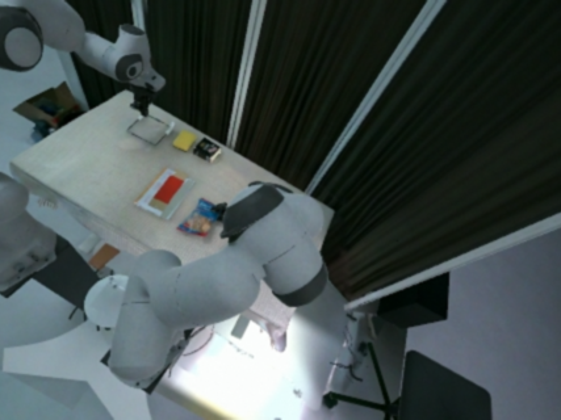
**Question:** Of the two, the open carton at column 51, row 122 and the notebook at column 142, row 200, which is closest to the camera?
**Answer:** The notebook.

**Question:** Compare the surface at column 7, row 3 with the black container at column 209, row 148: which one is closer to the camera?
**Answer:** The surface at column 7, row 3.

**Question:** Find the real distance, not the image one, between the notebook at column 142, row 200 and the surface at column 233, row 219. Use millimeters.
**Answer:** Approx. 783 mm.

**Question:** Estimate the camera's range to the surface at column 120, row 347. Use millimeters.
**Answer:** Approx. 482 mm.

